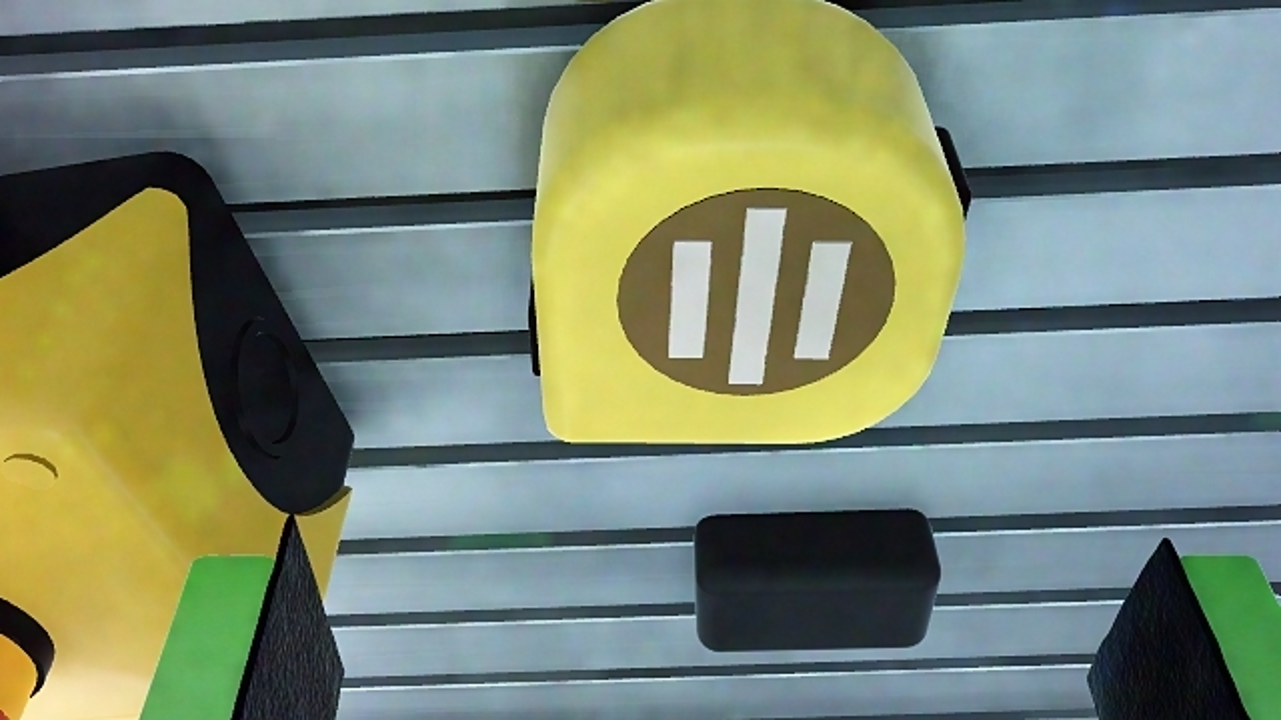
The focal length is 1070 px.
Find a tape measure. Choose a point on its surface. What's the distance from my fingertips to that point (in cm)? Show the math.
Where the fingertips would meet: pixel (714, 527), depth ≈ 11.2 cm
Tape measure: pixel (717, 167), depth ≈ 12.2 cm
Ahead = object depth - fingertip depth = 12.2 - 11.2 = 1.0 cm
Right of the fingertips ≈ 0.1 cm
Down from the fingertips ≈ -3.9 cm
Straight-line distance = √(ahead² + right² + down²) = √(1.0² + 0.1² + (-3.9)²) = 4.0 cm
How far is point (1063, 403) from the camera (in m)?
0.201
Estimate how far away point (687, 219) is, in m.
0.127
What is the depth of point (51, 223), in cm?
14.8
